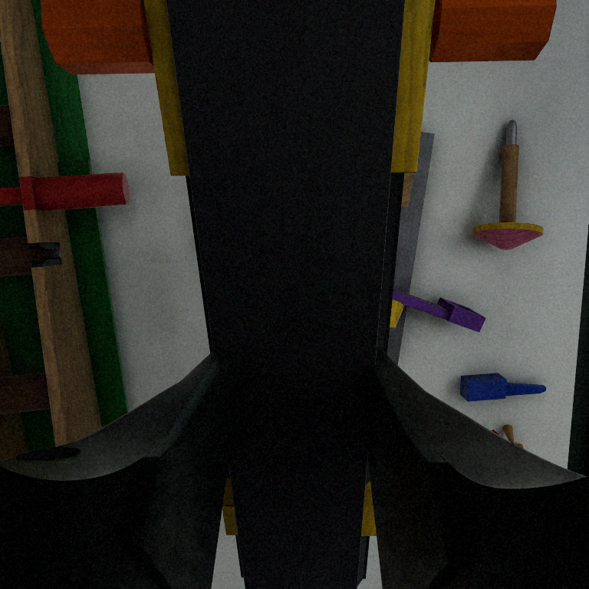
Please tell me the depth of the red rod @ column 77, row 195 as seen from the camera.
26.1 cm.
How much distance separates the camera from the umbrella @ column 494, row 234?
Maybe 30.8 cm.
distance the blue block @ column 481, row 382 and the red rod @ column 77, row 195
Roughly 27.0 cm.
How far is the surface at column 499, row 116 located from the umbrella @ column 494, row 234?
I'd say 7.5 cm.
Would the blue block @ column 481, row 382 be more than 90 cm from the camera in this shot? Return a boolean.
False
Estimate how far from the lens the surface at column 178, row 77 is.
9.0 cm, roughly.
